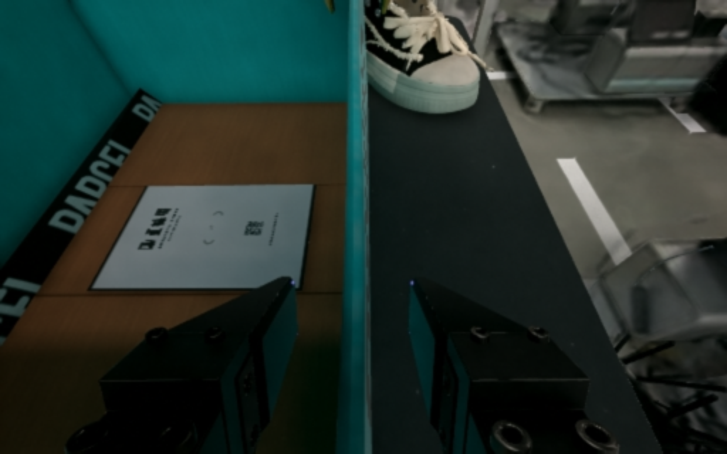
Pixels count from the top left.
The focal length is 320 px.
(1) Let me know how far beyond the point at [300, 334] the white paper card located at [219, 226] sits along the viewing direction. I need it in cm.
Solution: 5.4 cm
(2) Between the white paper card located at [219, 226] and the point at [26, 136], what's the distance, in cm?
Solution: 17.5 cm
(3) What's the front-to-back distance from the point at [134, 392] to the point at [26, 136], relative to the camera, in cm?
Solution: 21.8 cm
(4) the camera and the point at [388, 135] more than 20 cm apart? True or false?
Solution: true
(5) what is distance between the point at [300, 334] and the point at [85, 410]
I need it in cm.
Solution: 13.9 cm
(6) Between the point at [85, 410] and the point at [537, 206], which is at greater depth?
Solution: the point at [537, 206]
